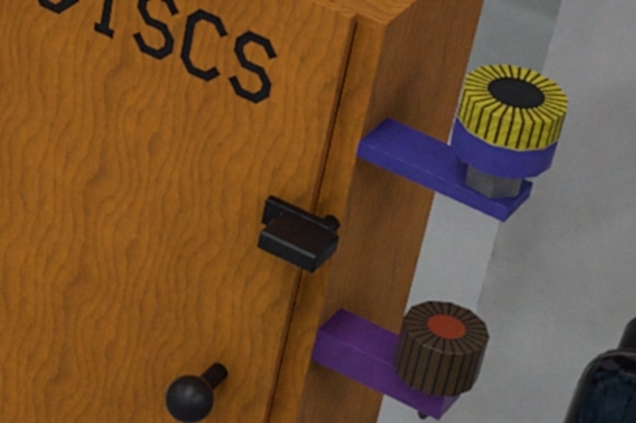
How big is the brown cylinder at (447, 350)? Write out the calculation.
Physical span ≈ 4.1 cm
Endpoints: (399, 337), (483, 360)
Span in pixels = √((483 − 399)² + (360 − 337)²) = 87 px
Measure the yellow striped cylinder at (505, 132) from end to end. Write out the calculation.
Physical span ≈ 6.0 cm
Endpoints: (490, 197), (522, 67)
Span in pixels = √((522 − 490)² + (197 − 67)²) = 134 px
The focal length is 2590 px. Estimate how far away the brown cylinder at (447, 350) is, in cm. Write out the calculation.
Depth = focal length × physical span ÷ span in pixels = 2590 × 4.1 ÷ 87 = 122.1 cm
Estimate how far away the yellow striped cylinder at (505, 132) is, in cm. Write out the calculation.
Depth = focal length × physical span ÷ span in pixels = 2590 × 6.0 ÷ 134 = 116.0 cm
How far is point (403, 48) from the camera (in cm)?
116.9
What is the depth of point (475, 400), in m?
1.65
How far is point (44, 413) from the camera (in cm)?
133.8
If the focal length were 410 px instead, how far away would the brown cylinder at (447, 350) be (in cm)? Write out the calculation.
Depth = focal length × physical span ÷ span in pixels = 410 × 4.1 ÷ 87 = 19.3 cm
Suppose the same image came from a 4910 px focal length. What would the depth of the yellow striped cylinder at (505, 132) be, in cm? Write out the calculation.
Depth = focal length × physical span ÷ span in pixels = 4910 × 6.0 ÷ 134 = 219.9 cm
